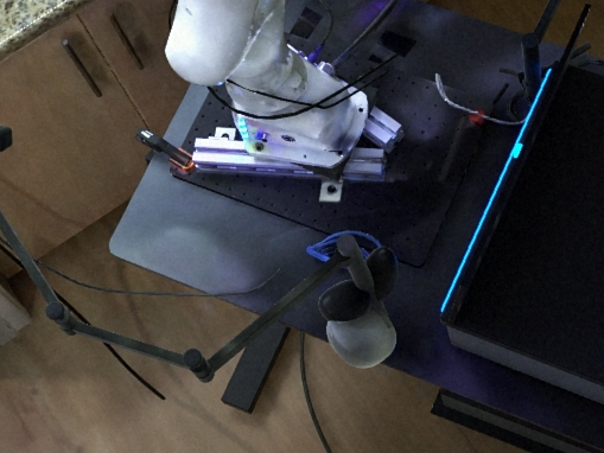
Q1. How far does the camera sit from the spot at <375, 396>?
1: 1.6 metres
2: 3.1 metres
A1. 2: 3.1 metres

Q2. distance camera the spot at <226, 58>
1: 2.1 metres
2: 3.2 metres
A2. 1: 2.1 metres

Q3. For the log: distance between the black box located at <550, 242> and the spot at <210, 403>?
1: 0.5 metres
2: 1.1 metres
3: 0.7 metres
A3. 2: 1.1 metres

